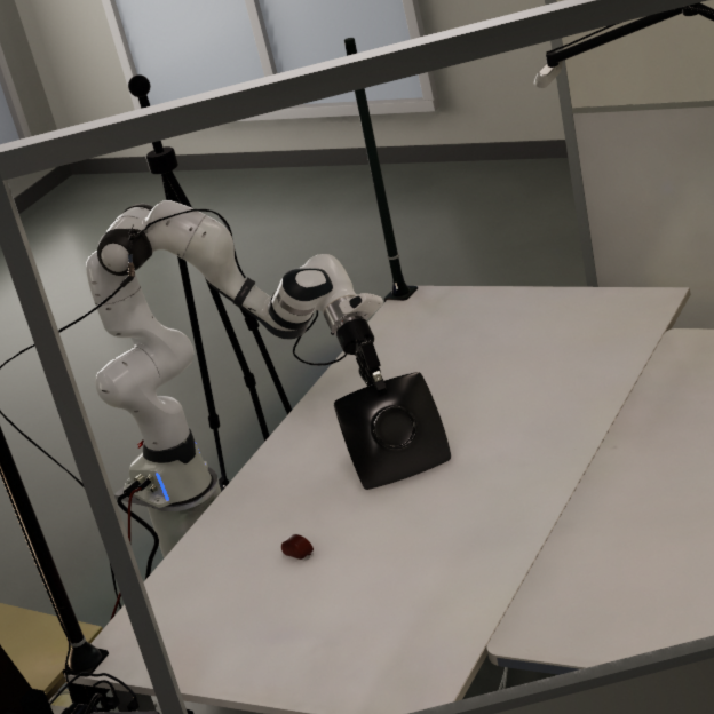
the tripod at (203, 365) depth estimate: 463 cm
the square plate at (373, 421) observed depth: 340 cm
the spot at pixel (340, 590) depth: 312 cm
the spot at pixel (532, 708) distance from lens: 228 cm
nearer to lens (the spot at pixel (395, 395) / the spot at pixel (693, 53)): The spot at pixel (395, 395)
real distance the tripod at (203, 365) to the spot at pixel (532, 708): 250 cm
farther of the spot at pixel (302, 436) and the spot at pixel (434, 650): The spot at pixel (302, 436)
